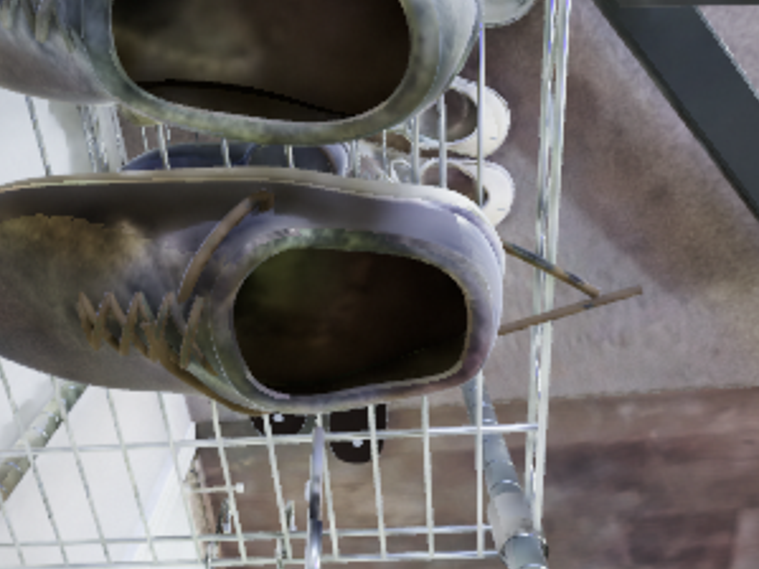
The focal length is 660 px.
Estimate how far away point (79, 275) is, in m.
0.27
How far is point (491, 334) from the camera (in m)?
0.23
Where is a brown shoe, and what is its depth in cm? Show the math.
Position in the image: (239, 313)
Endpoints: (271, 167), (271, 414)
Apparent size = 414 - 167 = 247 px
Real size: about 11.1 cm
Depth = focal length * real size / apparent size = 660 * 11.1 / 247 = 29.7 cm
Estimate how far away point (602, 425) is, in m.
1.03
